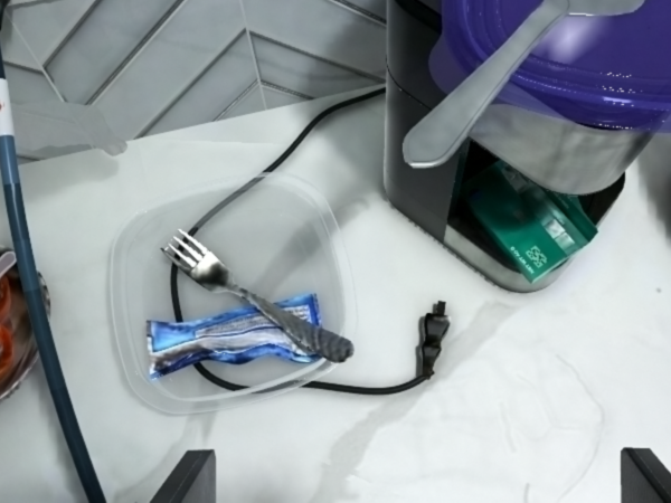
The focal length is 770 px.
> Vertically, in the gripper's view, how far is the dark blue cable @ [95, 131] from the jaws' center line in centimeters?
You need 8.6 cm up.
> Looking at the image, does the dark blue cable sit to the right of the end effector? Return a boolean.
False
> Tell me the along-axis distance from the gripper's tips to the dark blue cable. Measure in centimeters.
It's 37.5 cm.
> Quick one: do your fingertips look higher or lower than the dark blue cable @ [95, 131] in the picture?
The fingertips are lower in the picture.
